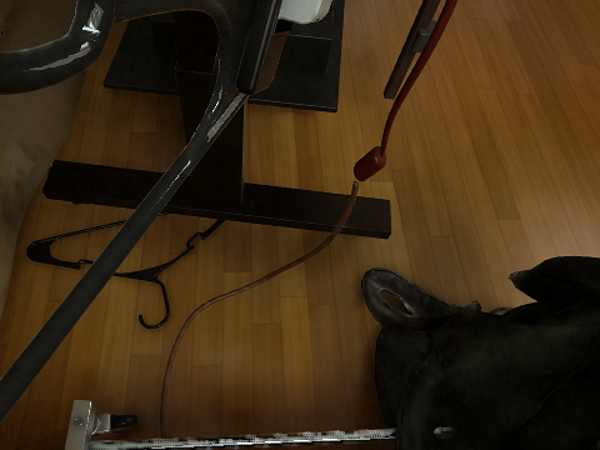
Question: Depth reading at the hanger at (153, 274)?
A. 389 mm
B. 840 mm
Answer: B. 840 mm

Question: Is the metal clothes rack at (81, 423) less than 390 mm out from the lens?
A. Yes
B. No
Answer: B. No

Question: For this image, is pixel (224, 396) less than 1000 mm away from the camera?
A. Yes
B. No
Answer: A. Yes

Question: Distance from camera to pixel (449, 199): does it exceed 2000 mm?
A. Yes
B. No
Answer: B. No

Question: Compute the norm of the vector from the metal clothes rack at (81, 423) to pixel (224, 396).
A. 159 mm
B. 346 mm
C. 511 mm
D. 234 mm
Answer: D. 234 mm

